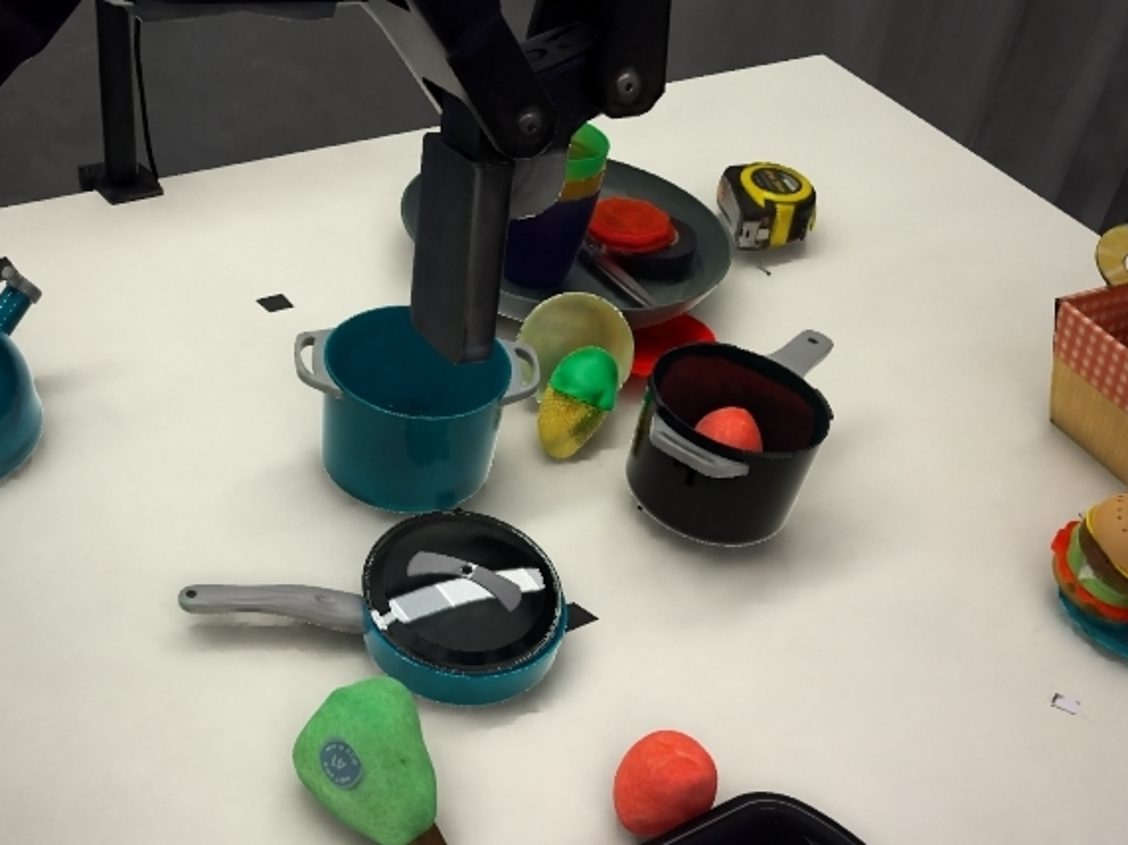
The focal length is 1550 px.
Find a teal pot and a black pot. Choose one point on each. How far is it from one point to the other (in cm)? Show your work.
Teal pot: pixel (384, 376), depth ≈ 100.0 cm
Black pot: pixel (712, 512), depth ≈ 92.6 cm
Gap in the image plane ≈ 21.9 cm
Depth gap = 100.0 − 92.6 = 7.4 cm
Straight-line distance = √(gap in the image plane² + depth gap²) = √(21.9² + 7.4²) = 23.1 cm
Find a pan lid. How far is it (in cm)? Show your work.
Pixel: (429, 581)
Opposite edges: (361, 591), (562, 591)
Apparent size = 562 − 361 = 201 px
Physical size ≈ 11.3 cm
Depth = focal length × physical size / apparent size = 1550 × 11.3 / 201 = 87.1 cm
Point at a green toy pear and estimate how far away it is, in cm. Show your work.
Pixel: (338, 767)
Opposite edges: (318, 800), (434, 768)
Apparent size = √((434 − 318)² + (800 − 768)²) = 120 px
Physical size ≈ 5.8 cm
Depth = focal length × physical size / apparent size = 1550 × 5.8 / 120 = 74.9 cm
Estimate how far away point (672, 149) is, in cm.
135.6
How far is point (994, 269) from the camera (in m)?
1.277
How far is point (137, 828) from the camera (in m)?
0.748
